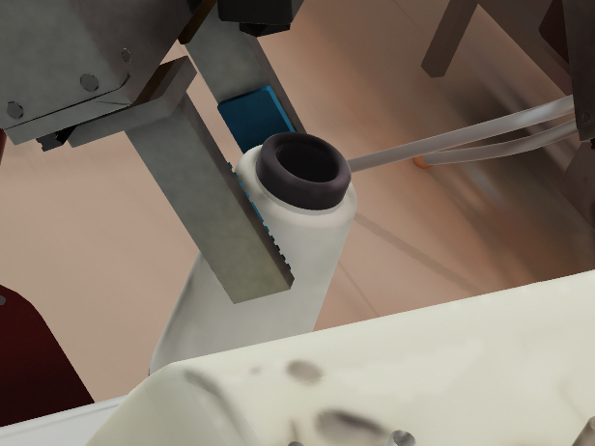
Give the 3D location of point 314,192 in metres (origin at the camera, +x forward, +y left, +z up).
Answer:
(0.456, -0.006, 0.010)

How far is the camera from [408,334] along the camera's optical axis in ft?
1.081

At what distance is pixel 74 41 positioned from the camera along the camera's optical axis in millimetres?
376

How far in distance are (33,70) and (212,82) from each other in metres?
0.114

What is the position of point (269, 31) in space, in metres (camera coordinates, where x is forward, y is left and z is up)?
(0.434, 0.009, 0.060)

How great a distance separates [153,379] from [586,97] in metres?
0.423

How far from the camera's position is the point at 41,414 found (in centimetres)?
121.1

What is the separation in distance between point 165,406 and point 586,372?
4.22 inches

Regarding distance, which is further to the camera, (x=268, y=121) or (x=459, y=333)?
(x=268, y=121)

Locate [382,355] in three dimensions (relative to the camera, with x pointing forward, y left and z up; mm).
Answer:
(321, -19, -31)

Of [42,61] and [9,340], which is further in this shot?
[9,340]

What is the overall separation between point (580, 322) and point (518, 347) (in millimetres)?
24

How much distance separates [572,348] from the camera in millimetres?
345

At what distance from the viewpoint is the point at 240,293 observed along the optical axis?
46.6cm

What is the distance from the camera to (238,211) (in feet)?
1.460

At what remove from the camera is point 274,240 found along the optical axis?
46.2 cm

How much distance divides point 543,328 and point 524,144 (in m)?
1.673

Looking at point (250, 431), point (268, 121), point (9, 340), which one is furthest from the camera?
point (9, 340)

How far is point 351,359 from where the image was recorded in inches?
12.45

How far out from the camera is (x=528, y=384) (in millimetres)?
330

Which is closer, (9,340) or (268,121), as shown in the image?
(268,121)

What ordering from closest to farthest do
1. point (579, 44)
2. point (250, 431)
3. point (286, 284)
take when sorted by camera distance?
point (250, 431), point (286, 284), point (579, 44)

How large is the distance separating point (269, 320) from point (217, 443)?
194 mm
